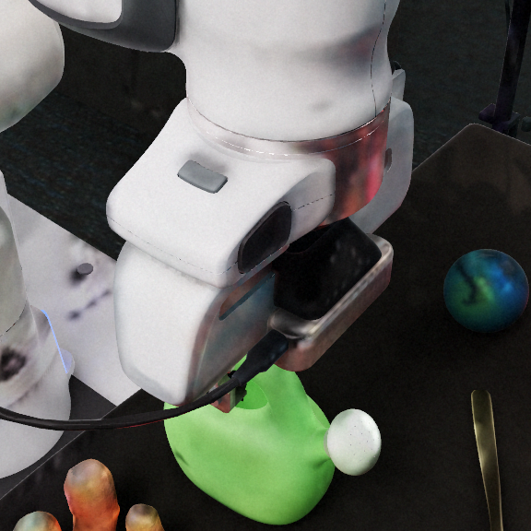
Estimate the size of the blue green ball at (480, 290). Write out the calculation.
True size ≈ 6.2 cm
Opposite edges: (443, 290), (529, 290)
Size in the image = 529 − 443 = 86 px
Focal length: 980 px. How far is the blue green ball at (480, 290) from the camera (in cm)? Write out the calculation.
Depth = focal length × true size / size in the image = 980 × 6.2 / 86 = 70.7 cm
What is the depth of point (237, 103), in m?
0.39
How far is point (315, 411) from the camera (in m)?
0.59
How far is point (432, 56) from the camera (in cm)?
218.2
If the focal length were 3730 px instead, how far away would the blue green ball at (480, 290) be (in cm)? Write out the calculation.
Depth = focal length × true size / size in the image = 3730 × 6.2 / 86 = 268.9 cm
